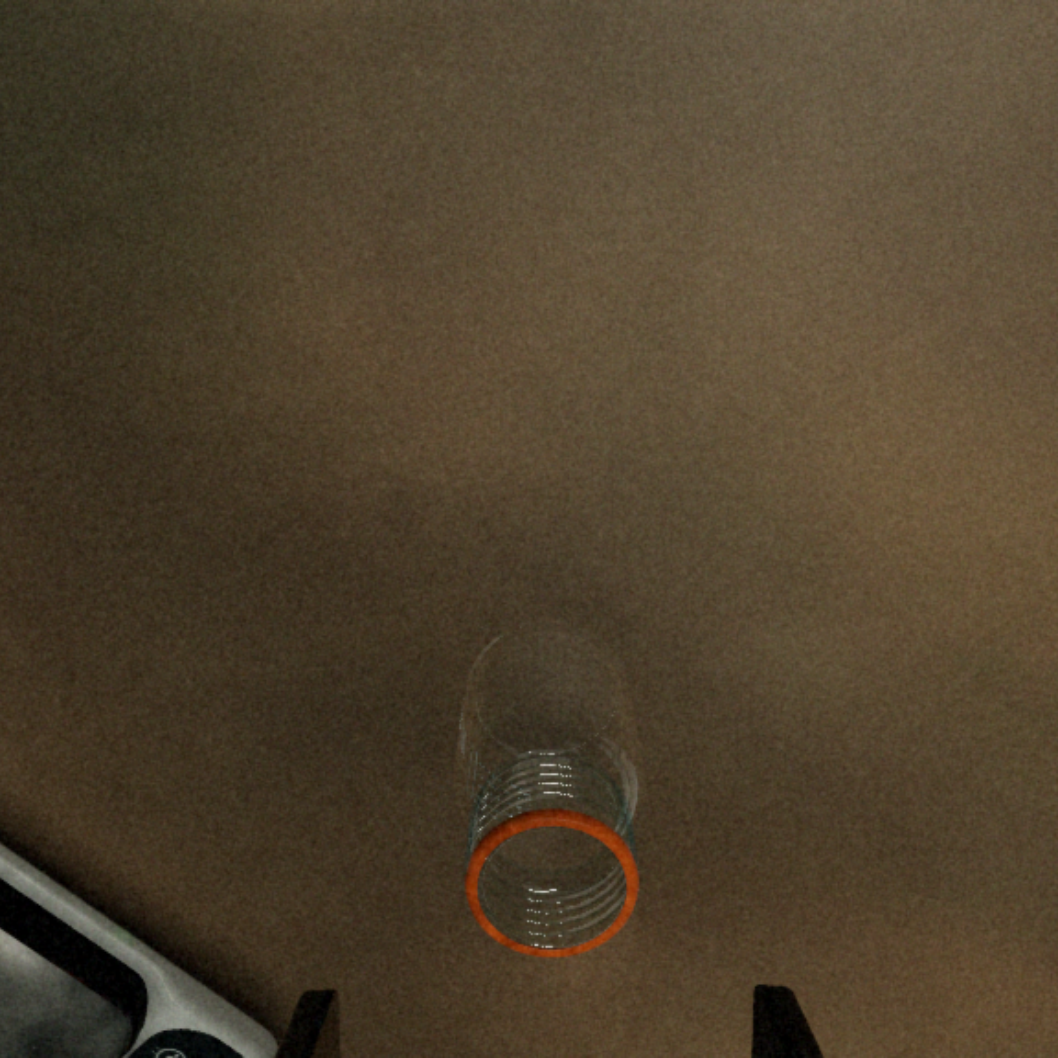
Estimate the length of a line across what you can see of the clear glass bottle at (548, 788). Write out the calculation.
Real size ≈ 5.2 cm
Endpoints: (455, 788), (642, 788)
Size in the image = 642 - 455 = 187 px
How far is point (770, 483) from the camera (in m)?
0.285
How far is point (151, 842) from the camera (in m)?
0.329
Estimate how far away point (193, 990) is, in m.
0.331
